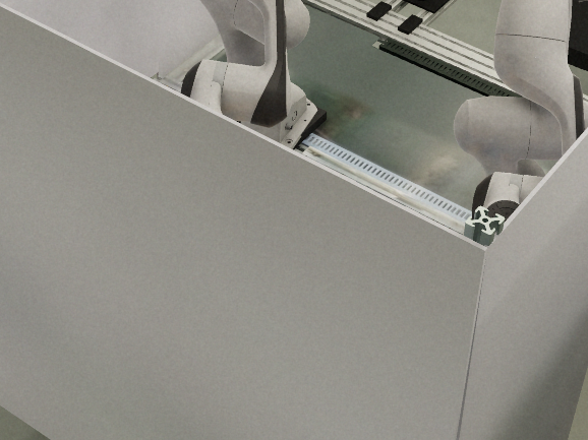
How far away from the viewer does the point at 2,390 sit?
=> Approximately 227 cm.
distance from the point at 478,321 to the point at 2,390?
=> Just about 120 cm.
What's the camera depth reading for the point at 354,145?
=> 271 cm or so.
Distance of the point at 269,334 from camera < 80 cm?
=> No
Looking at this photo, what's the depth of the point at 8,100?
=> 164 cm from the camera.
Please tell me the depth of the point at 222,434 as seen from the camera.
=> About 184 cm.
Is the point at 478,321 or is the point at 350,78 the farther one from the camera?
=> The point at 350,78 is farther.
